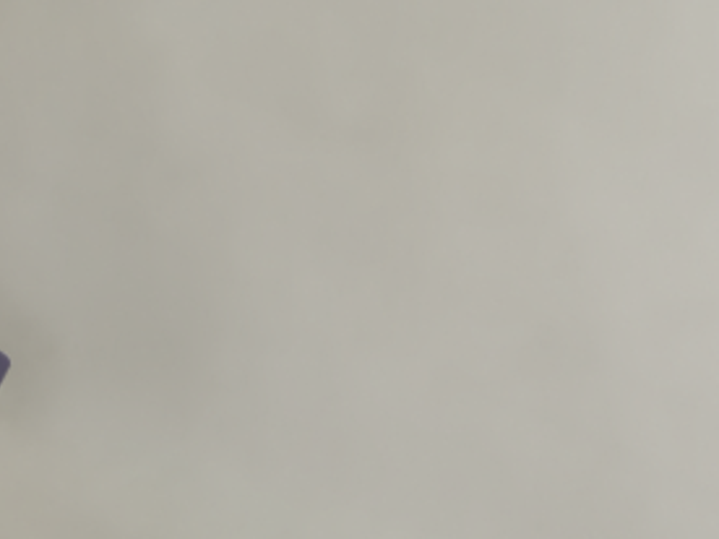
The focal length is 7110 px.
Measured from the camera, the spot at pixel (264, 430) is five hundred forty-eight millimetres away.
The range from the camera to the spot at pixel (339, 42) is five hundred twenty-nine millimetres.
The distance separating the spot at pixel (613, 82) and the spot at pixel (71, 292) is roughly sixty-one millimetres.
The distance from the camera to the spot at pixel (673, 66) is five hundred ten millimetres.
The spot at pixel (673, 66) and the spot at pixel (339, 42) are thirty-one millimetres apart.
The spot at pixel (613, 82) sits five hundred fourteen millimetres from the camera.
